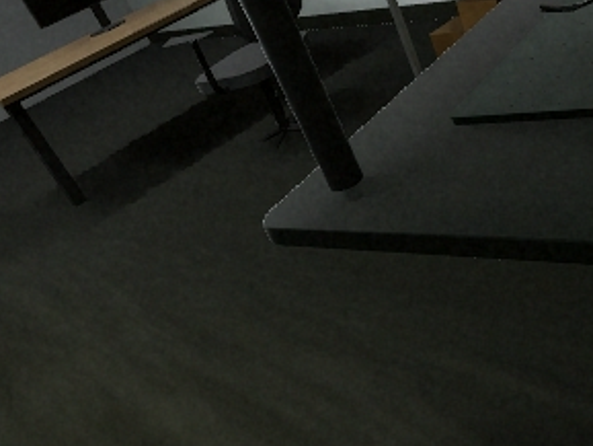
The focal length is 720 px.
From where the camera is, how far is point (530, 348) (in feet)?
5.024

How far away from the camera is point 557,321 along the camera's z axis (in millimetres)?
1564

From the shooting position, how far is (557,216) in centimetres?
46.6

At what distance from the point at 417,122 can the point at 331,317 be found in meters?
1.342

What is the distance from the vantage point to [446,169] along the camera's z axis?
596 mm

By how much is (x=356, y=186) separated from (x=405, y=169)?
47 millimetres

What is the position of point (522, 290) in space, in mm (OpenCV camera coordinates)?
(560, 168, 1717)

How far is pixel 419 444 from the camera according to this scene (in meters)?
1.446

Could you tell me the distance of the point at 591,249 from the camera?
42.8 centimetres

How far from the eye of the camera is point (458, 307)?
1.779 meters

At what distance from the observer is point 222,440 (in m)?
1.759

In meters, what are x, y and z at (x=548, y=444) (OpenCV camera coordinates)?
(0.477, 0.423, 1.287)

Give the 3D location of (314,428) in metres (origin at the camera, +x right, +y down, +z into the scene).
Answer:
(0.044, 0.469, 1.642)

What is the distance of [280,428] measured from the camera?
66.89 inches

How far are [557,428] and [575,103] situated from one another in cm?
92.7
